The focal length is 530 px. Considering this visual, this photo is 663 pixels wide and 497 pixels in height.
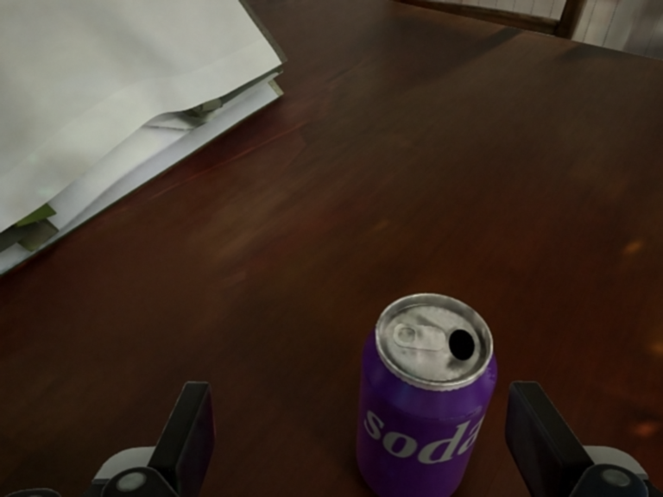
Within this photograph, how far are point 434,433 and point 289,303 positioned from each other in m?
0.211

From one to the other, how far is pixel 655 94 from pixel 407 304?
0.650 m

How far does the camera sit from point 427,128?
64.9 cm

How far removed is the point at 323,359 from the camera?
393 millimetres

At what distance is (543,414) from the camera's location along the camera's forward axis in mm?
135

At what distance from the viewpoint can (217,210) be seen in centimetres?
52.7

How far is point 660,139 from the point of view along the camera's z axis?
2.076 feet

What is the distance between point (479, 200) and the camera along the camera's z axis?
0.540 m

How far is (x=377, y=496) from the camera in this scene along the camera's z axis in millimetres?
318

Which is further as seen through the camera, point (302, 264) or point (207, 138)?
point (207, 138)

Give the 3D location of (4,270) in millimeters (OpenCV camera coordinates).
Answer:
(-280, 19, 455)

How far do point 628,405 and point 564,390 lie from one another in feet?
0.139

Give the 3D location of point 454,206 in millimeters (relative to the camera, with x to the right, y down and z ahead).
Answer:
(123, -42, 533)

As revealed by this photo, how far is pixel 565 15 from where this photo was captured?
105.9cm

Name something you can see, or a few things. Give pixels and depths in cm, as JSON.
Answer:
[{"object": "purple can", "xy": [430, 450], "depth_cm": 25.5}]

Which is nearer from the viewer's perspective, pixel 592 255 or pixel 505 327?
pixel 505 327

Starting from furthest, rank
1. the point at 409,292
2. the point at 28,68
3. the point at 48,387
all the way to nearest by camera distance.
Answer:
the point at 28,68 → the point at 409,292 → the point at 48,387

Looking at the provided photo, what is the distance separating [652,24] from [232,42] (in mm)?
1162
